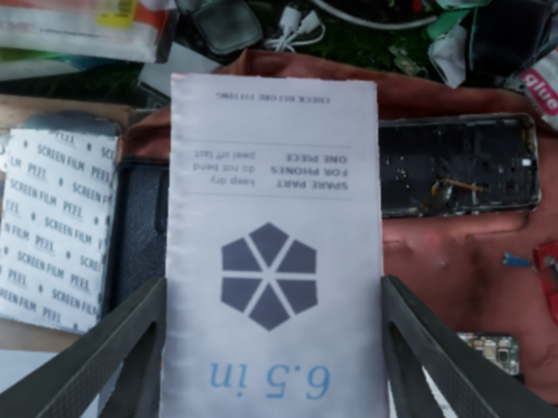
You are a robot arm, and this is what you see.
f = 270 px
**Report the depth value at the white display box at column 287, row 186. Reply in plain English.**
Relative to the camera, the white display box at column 287, row 186 sits at a depth of 10.2 cm.

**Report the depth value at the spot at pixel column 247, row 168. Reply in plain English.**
Relative to the camera, the spot at pixel column 247, row 168 sits at a depth of 10.3 cm.

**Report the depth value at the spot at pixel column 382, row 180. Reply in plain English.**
Relative to the camera, the spot at pixel column 382, row 180 sits at a depth of 23.3 cm.

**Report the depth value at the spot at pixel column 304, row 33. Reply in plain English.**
Relative to the camera, the spot at pixel column 304, row 33 sits at a depth of 23.7 cm.

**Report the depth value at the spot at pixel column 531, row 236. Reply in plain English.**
Relative to the camera, the spot at pixel column 531, row 236 sits at a depth of 23.6 cm.

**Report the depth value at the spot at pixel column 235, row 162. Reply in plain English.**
Relative to the camera, the spot at pixel column 235, row 162 sits at a depth of 10.3 cm.

